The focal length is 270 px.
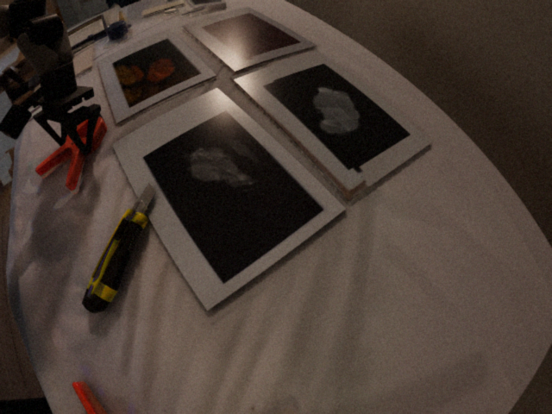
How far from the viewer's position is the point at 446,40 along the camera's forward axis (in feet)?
3.20

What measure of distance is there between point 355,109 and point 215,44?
0.34m

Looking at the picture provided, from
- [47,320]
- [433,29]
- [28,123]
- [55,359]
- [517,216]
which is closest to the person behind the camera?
[55,359]

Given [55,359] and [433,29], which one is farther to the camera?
[433,29]

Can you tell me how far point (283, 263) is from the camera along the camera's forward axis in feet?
0.98

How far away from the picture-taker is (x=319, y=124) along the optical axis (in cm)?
39.2

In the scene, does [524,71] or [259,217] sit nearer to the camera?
[259,217]

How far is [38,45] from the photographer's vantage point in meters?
0.21

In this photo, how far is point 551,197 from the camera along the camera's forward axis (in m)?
0.80

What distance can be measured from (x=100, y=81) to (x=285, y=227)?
0.52 meters

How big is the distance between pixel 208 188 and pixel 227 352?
198mm

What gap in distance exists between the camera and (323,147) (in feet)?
1.22

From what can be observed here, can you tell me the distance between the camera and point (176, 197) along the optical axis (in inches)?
12.95

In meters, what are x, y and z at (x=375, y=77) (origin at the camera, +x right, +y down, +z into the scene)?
(0.199, -0.259, 0.471)

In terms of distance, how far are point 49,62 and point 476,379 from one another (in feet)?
2.27

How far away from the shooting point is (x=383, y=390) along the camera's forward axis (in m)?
0.23

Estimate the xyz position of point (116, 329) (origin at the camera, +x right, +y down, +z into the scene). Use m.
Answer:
(-0.185, 0.141, 0.252)

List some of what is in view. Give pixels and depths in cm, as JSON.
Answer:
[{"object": "orange spring clamp", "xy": [45, 169], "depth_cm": 33.6}]
